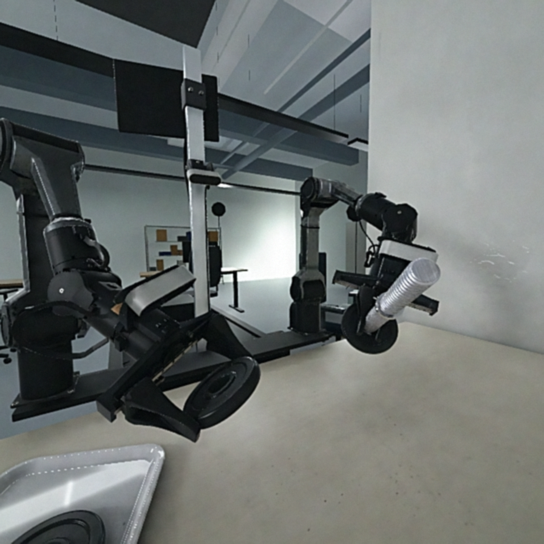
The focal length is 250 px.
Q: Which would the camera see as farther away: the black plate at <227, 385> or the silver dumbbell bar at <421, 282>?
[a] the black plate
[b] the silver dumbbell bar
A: a
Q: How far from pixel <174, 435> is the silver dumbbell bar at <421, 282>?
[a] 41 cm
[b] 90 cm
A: a
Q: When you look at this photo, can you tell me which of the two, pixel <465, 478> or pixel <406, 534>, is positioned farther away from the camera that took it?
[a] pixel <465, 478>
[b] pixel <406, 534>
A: a
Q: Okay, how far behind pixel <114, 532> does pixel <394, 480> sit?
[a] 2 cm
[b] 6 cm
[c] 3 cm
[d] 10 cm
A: b
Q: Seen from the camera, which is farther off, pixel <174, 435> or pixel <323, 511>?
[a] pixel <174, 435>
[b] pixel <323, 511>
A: a
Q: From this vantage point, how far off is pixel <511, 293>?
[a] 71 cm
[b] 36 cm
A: a
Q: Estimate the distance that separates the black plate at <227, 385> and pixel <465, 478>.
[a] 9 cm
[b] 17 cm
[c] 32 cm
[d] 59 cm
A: c
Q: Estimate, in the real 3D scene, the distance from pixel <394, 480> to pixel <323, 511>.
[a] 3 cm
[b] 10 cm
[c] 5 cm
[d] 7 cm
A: b
